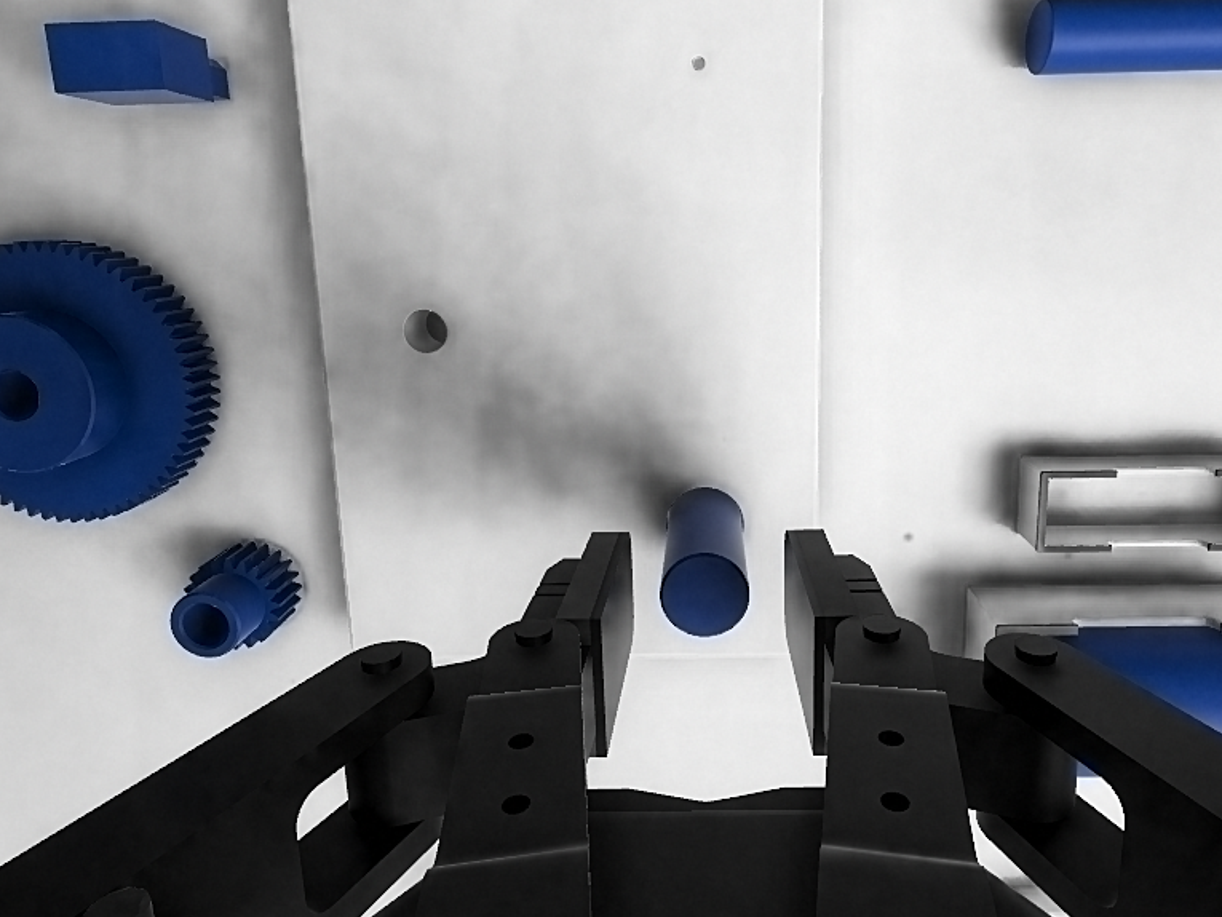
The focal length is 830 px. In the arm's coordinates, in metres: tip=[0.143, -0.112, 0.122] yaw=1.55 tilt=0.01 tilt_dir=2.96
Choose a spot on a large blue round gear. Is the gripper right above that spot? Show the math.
Large blue round gear: pixel (0, 358)
Where the gripper would land: (708, 508)
Error right in the picture ≈ -0.145 m
Error up in the picture ≈ 0.041 m
Picture right, in the arm's axes = (cos(yaw), sin(yaw)) = (cos(1.55), sin(1.55)) = (0.021, 1.000)
Picture up, in the arm's axes = (-sin(yaw), cos(yaw)) = (-1.000, 0.021)
Move = error right × picture right + error up × picture up = -0.145 × (0.021, 1.000) + 0.041 × (-1.000, 0.021) = (-0.044, -0.144) m
Goal = tip + move = (0.143, -0.112) + (-0.044, -0.144) = (0.099, -0.256) m
Distance to move = √((-0.044)² + (-0.144)²) = 0.151 m
Lined up (within 0.02 m)? 0.151 ≥ 0.02, so no
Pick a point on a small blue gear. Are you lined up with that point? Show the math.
Small blue gear: pixel (230, 598)
Where the gripper would land: (708, 508)
Error right in the picture ≈ -0.104 m
Error up in the picture ≈ -0.012 m
Picture right, in the arm's axes = (cos(yaw), sin(yaw)) = (cos(1.55), sin(1.55)) = (0.021, 1.000)
Picture up, in the arm's axes = (-sin(yaw), cos(yaw)) = (-1.000, 0.021)
Move = error right × picture right + error up × picture up = -0.104 × (0.021, 1.000) + (-0.012) × (-1.000, 0.021) = (0.010, -0.104) m
Goal = tip + move = (0.143, -0.112) + (0.010, -0.104) = (0.153, -0.216) m
Distance to move = √(0.010² + (-0.104)²) = 0.104 m
Lined up (within 0.02 m)? 0.104 ≥ 0.02, so no
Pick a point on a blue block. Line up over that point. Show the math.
Blue block: pixel (128, 59)
Where the gripper would land: (708, 508)
Error right in the picture ≈ -0.107 m
Error up in the picture ≈ 0.098 m
Picture right, in the arm's axes = (cos(yaw), sin(yaw)) = (cos(1.55), sin(1.55)) = (0.021, 1.000)
Picture up, in the arm's axes = (-sin(yaw), cos(yaw)) = (-1.000, 0.021)
Move = error right × picture right + error up × picture up = -0.107 × (0.021, 1.000) + 0.098 × (-1.000, 0.021) = (-0.100, -0.105) m
Goal = tip + move = (0.143, -0.112) + (-0.100, -0.105) = (0.043, -0.217) m
Distance to move = √((-0.100)² + (-0.105)²) = 0.145 m
Lined up before the move (within 0.02 m)? 0.145 ≥ 0.02, so no
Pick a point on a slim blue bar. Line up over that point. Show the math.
Slim blue bar: pixel (1216, 35)
Where the gripper would land: (708, 508)
Error right in the picture ≈ 0.101 m
Error up in the picture ≈ 0.101 m
Picture right, in the arm's axes = (cos(yaw), sin(yaw)) = (cos(1.55), sin(1.55)) = (0.021, 1.000)
Picture up, in the arm's axes = (-sin(yaw), cos(yaw)) = (-1.000, 0.021)
Move = error right × picture right + error up × picture up = 0.101 × (0.021, 1.000) + 0.101 × (-1.000, 0.021) = (-0.099, 0.103) m
Goal = tip + move = (0.143, -0.112) + (-0.099, 0.103) = (0.044, -0.009) m
Distance to move = √((-0.099)² + 0.103²) = 0.143 m
Lined up before the move (within 0.02 m)? 0.143 ≥ 0.02, so no
